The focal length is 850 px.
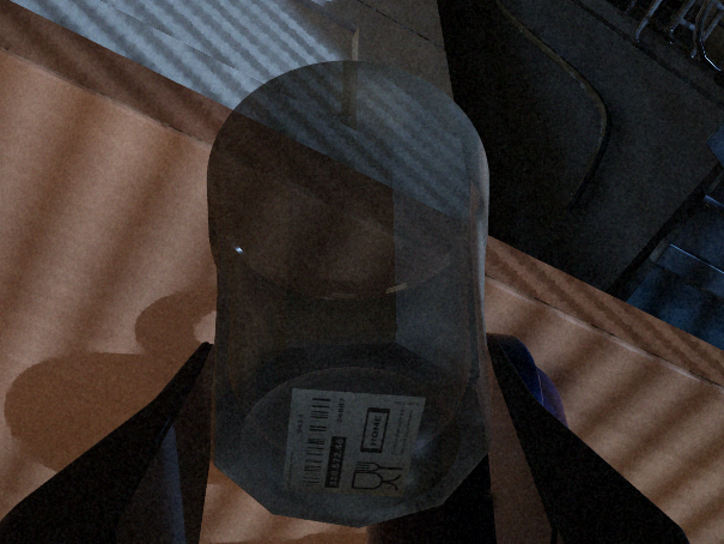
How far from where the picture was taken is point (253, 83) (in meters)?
0.359

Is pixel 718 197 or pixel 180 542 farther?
pixel 718 197

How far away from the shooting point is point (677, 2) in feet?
3.063

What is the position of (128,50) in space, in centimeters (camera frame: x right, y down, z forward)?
(-8.8, -8.4, 32.6)

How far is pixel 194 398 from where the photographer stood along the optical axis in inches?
7.43

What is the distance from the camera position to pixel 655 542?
13.7cm

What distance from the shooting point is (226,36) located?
0.388 m

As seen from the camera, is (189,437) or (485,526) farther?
(485,526)

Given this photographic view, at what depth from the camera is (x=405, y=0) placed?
21.60 inches

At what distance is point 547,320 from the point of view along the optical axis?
1.075 feet

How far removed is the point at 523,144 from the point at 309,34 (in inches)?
7.37

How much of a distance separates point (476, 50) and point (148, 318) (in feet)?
1.579

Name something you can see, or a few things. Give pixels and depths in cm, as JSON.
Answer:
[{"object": "clear glass", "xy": [357, 144], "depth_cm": 21.2}]

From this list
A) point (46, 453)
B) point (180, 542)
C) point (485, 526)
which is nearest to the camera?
point (180, 542)

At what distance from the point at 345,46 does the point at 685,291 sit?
0.700ft

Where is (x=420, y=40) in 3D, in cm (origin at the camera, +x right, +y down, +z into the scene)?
(3.5, -13.8, 50.9)

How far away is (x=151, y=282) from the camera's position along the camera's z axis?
318mm

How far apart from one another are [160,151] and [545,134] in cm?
31.9
